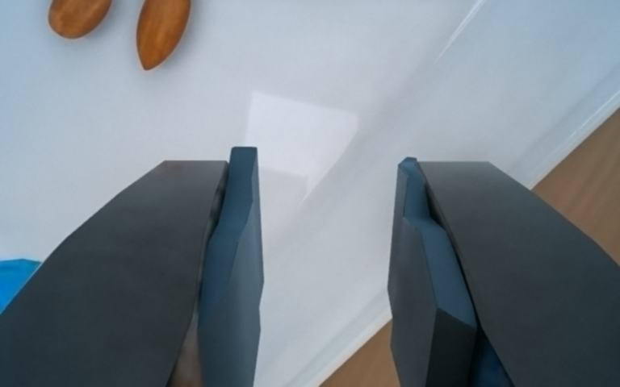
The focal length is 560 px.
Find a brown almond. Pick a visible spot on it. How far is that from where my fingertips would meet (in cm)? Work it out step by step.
Where the fingertips would meet: at (324, 233), depth: about 8.1 cm
Brown almond: at (157, 26), depth: about 13.1 cm
Ahead = object depth - fingertip depth = 13.1 - 8.1 = 5.0 cm
Right of the fingertips: about -3.8 cm
Down from the fingertips: about -4.5 cm
Total distance = sqrt(ahead^2 + right^2 + down^2) = sqrt(5.0^2 + (-3.8)^2 + (-4.5)^2) = 7.7 cm
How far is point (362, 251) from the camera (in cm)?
14.2
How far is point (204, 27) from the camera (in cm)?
13.8
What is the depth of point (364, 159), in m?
0.150
